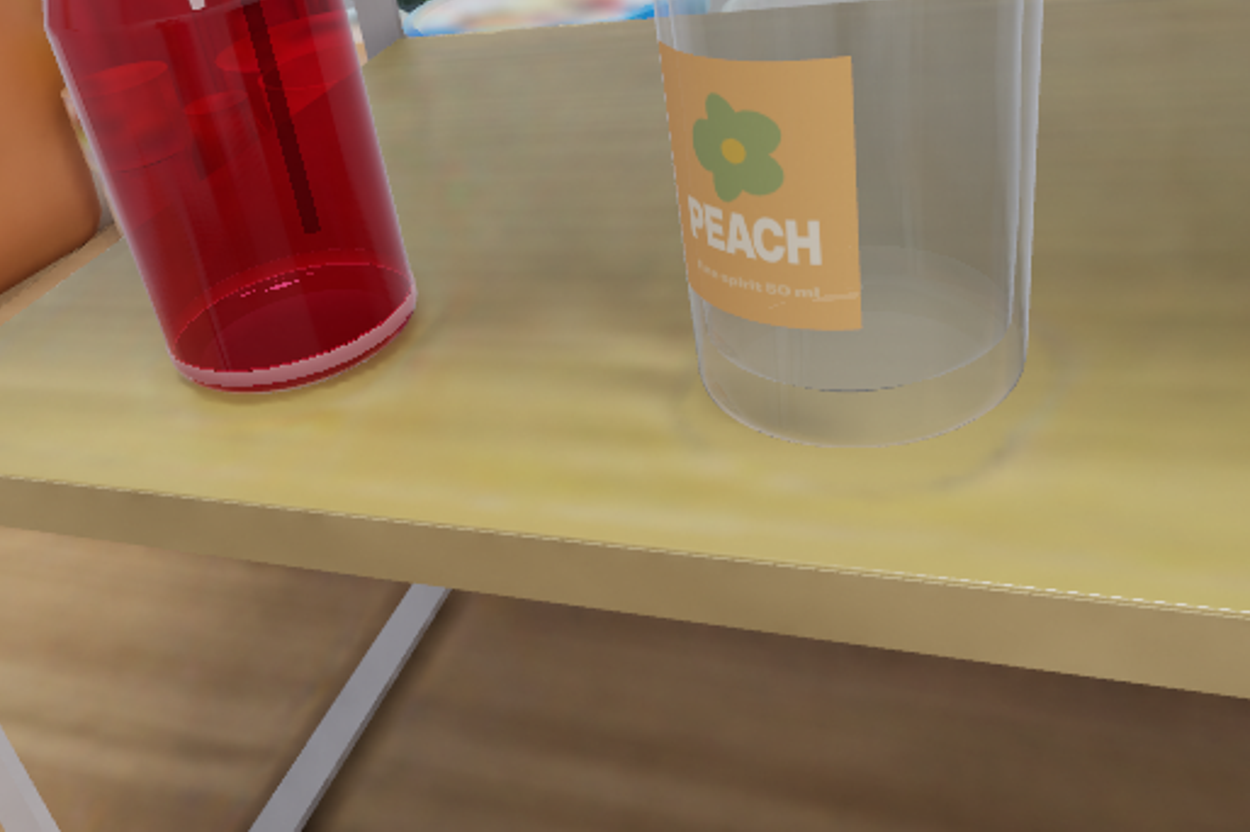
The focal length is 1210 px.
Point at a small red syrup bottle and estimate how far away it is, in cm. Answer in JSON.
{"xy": [283, 149], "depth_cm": 16.1}
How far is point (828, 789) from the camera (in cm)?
30.6
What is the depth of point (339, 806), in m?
0.331
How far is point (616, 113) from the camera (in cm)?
25.9
